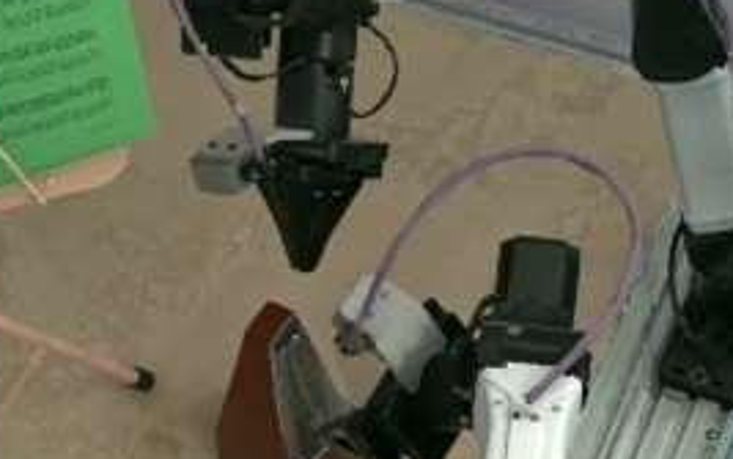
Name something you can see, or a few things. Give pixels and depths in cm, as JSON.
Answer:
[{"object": "brown wooden metronome", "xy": [256, 413], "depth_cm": 130.3}]

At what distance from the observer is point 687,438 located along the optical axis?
1409 millimetres

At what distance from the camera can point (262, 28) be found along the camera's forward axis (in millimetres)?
1198

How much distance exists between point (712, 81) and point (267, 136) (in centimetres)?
32.0

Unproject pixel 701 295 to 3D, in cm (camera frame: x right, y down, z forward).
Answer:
(29.0, 5.7, 144.6)

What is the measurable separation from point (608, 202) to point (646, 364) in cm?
17.0

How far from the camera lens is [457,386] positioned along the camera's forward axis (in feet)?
3.443

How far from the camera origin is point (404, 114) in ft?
5.360

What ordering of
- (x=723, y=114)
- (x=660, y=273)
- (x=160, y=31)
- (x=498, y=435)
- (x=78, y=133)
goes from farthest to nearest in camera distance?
(x=160, y=31) > (x=660, y=273) > (x=723, y=114) > (x=78, y=133) > (x=498, y=435)

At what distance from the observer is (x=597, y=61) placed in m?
1.738

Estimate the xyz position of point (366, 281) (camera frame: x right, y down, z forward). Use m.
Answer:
(0.000, 0.037, 1.171)

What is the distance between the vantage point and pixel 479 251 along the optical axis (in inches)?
60.27

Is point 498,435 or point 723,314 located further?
point 723,314

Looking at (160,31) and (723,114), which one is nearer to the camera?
(723,114)

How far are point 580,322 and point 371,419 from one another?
373 mm

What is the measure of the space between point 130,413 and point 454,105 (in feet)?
1.487

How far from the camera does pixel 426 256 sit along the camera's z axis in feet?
5.015

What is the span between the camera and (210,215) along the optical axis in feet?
5.132
